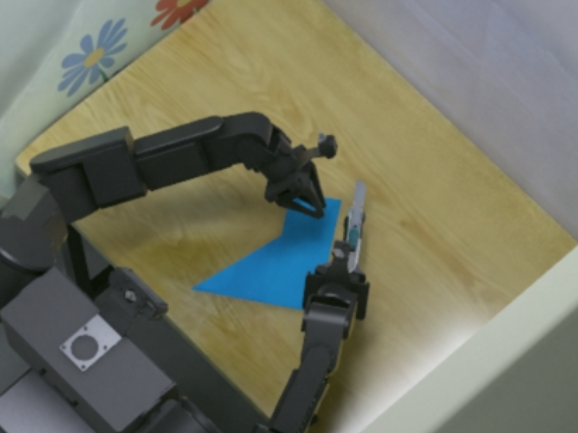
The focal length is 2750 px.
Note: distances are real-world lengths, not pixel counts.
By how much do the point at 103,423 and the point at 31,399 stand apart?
6.33 inches

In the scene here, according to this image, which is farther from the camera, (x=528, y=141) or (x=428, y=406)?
(x=528, y=141)

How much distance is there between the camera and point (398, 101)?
4.63 meters

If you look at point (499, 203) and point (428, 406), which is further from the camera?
point (499, 203)

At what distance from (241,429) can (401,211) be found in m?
0.80

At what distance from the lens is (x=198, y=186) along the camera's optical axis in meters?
4.57

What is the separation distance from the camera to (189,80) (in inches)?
183.22

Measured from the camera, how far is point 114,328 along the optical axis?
12.994ft

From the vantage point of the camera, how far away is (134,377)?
3.93 metres

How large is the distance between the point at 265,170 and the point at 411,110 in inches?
14.52

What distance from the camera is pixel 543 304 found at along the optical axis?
11.773ft

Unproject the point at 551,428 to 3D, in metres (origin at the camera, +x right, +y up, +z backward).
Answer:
(0.375, -0.302, -3.919)

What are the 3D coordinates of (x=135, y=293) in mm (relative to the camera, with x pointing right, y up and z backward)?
(-220, -110, -3942)

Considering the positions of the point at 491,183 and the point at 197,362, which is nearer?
the point at 491,183

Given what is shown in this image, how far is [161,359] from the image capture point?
5238mm

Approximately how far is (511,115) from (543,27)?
31.7 centimetres

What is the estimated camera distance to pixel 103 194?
4.36 m
